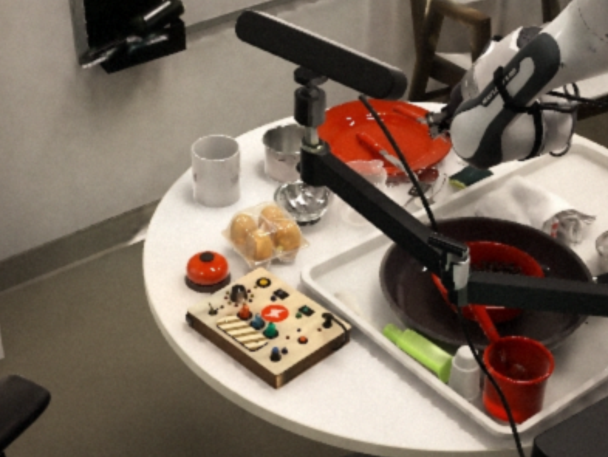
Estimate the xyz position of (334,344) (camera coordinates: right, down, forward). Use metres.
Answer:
(0.044, 0.165, 1.677)

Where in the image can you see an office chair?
(0, 422)

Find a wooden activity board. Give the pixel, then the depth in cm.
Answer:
[254, 316], 170.6 cm

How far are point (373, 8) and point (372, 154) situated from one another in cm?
124.9

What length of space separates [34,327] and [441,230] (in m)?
1.34

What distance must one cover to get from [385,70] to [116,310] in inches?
77.60

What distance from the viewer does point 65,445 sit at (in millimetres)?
2530

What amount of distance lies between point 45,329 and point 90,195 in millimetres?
362

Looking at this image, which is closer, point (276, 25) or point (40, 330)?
point (276, 25)

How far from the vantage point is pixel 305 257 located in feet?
6.13

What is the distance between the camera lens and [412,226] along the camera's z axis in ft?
3.36

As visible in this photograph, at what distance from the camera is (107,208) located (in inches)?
119.25

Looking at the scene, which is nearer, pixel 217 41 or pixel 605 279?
pixel 605 279

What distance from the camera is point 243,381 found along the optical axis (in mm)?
1637

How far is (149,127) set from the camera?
117.53 inches

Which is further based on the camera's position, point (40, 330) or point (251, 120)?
point (251, 120)

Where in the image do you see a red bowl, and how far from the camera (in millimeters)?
(481,248), 1798 millimeters

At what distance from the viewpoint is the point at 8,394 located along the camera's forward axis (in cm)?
167.2

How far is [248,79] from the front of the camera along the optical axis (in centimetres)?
311.1

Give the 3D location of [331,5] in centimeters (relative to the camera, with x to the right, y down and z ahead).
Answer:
(7.4, -59.6, 316.5)
